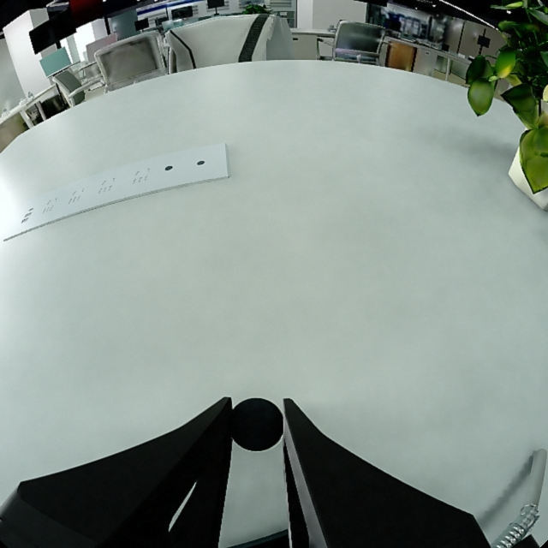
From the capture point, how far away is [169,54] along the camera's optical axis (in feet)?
1.908

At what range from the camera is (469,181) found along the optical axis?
232 mm

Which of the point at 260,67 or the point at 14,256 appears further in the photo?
the point at 260,67

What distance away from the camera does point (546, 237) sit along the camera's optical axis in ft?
0.609

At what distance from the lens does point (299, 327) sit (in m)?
0.143

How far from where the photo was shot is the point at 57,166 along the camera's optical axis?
0.930 feet

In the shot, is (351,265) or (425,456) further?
(351,265)

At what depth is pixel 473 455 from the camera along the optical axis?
0.299 feet

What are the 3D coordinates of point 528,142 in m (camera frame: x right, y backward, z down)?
(0.294, -0.173, -0.152)

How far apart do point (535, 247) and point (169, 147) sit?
1.389 ft

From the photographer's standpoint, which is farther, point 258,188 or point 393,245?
point 258,188

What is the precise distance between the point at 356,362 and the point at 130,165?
0.288 m

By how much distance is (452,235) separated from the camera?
0.597 ft

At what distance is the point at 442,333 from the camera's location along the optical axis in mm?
136

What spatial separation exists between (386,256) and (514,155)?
17.23 inches

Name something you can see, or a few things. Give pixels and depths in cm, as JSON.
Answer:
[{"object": "light grey flat strip", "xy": [118, 178], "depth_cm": 23.3}, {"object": "black stopper", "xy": [258, 429], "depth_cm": 7.6}]

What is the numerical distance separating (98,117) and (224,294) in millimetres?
532

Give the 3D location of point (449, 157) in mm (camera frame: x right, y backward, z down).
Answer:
(223, -261, -149)
